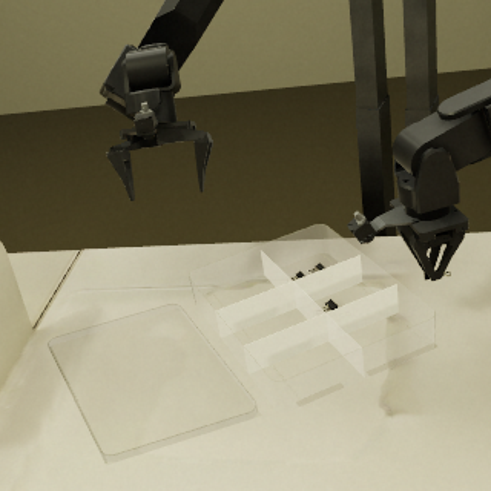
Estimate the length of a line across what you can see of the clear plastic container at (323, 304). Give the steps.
True size: about 25.7 cm
Edge pixels: (228, 346), (391, 276)
Size in pixels = sqrt((391 - 228)^2 + (346 - 276)^2) = 177 px
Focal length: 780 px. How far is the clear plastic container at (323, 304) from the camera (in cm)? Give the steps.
Distance = focal length * true size / size in pixels = 780 * 25.7 / 177 = 113.3 cm
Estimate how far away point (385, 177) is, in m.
1.537
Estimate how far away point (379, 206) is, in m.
1.555
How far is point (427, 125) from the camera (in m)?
0.956
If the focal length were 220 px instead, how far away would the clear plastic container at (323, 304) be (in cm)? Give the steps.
Distance = focal length * true size / size in pixels = 220 * 25.7 / 177 = 31.9 cm
